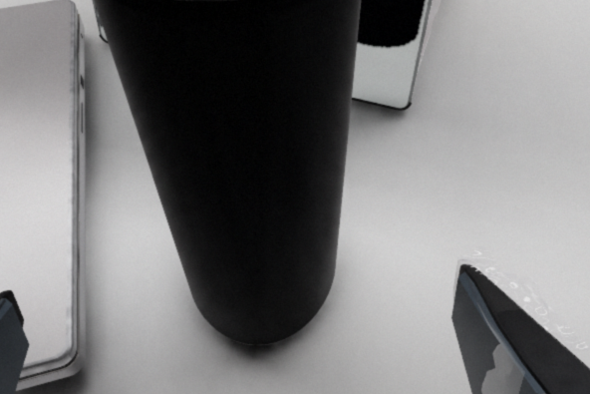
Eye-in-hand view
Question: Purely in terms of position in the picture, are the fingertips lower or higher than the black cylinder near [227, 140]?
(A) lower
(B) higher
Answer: A

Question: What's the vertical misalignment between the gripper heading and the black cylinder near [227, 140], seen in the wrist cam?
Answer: Up by 19 mm

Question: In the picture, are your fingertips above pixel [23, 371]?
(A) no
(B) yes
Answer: B

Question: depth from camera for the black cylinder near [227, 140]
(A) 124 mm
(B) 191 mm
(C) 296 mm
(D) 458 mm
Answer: A

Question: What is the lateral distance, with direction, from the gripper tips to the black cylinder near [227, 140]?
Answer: Left by 3 mm

